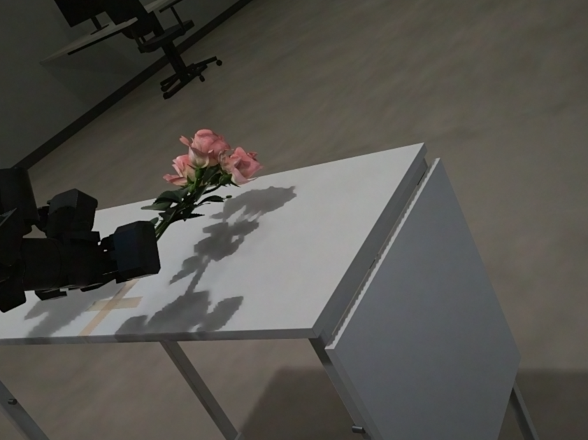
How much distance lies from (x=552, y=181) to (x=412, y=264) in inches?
57.53

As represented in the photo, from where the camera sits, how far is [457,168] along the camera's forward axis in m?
2.55

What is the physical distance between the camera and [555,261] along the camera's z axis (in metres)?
1.85

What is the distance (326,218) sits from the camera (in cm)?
93.7

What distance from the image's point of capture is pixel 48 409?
2393mm

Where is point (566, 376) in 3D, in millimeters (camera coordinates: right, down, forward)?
(590, 340, 1506)

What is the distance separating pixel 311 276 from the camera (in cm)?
82.3

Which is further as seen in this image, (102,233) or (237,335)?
(102,233)

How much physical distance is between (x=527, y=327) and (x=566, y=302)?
0.12 m

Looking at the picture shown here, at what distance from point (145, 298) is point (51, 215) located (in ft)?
0.72

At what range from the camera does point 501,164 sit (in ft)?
7.97

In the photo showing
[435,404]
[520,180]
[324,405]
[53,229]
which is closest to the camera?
[53,229]

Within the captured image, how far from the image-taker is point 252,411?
6.182 ft

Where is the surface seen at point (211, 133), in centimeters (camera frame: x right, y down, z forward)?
(-12.2, -12.8, 102.4)

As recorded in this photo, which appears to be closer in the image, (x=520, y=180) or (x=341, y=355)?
(x=341, y=355)

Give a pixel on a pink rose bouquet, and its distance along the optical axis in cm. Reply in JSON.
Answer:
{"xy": [202, 169], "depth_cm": 102.0}

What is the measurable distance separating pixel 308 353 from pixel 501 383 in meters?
0.96

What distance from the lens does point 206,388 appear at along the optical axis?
1.67m
